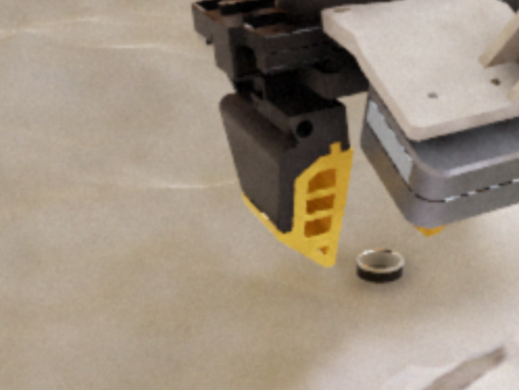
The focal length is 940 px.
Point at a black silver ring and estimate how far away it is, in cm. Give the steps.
Location: (380, 259)
Opposite edges: (356, 266), (404, 266)
Span in the image = 404 − 356 = 48 px
Real span ≈ 2.1 cm
Depth = focal length × real span ÷ span in the image = 940 × 2.1 ÷ 48 = 41.1 cm
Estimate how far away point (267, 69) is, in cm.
29.0
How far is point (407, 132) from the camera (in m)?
0.249
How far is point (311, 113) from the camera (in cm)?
30.0
